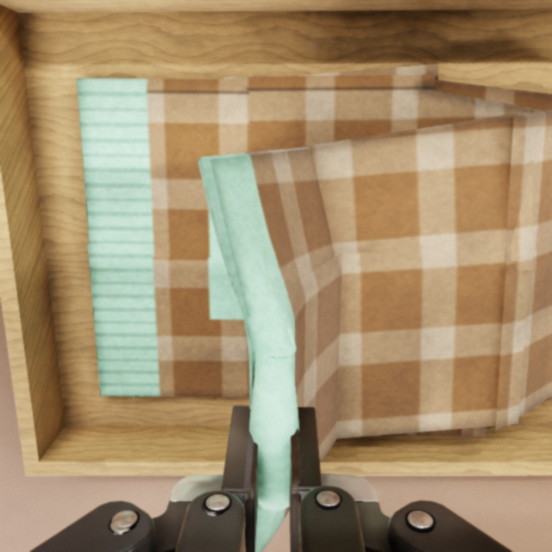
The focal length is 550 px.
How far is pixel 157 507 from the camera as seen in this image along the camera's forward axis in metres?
0.325

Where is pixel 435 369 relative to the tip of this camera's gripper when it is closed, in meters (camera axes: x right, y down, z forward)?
(0.070, -0.008, 0.077)

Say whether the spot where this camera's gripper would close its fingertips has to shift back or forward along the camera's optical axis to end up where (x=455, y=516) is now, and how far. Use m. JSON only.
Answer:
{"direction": "back", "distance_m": 0.051}

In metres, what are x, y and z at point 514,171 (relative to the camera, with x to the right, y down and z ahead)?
(0.093, -0.041, 0.214)

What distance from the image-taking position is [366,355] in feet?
0.760

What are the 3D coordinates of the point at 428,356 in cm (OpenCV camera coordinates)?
(6.5, 3.5, 23.4)

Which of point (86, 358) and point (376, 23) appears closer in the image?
point (376, 23)

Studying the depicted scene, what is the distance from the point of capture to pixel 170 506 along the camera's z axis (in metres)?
0.120

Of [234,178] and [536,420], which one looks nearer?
[234,178]

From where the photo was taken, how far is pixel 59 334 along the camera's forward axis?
0.960ft

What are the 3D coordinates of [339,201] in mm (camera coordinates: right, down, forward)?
(25, -30, 219)

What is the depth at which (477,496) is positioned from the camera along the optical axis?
1.056 ft

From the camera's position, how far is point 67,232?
10.97 inches

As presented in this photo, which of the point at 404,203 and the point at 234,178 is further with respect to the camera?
the point at 404,203

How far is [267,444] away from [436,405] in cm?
12.7

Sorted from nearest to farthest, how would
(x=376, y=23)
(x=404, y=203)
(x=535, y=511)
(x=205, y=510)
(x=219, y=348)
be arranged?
(x=205, y=510) < (x=404, y=203) < (x=376, y=23) < (x=219, y=348) < (x=535, y=511)

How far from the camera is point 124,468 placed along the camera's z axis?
273 millimetres

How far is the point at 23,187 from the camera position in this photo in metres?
0.257

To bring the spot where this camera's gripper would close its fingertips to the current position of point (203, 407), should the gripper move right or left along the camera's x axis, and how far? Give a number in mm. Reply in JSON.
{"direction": "left", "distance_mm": 40}

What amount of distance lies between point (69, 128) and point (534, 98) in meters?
0.222

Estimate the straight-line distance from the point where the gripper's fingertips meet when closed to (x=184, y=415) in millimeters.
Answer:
157

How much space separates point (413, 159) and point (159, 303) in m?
0.143

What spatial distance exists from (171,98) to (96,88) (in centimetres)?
3.5

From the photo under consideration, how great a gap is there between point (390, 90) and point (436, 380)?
0.436ft

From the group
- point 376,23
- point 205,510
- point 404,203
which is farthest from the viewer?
point 376,23

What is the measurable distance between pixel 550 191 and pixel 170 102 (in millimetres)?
173

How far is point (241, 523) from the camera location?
0.108 meters
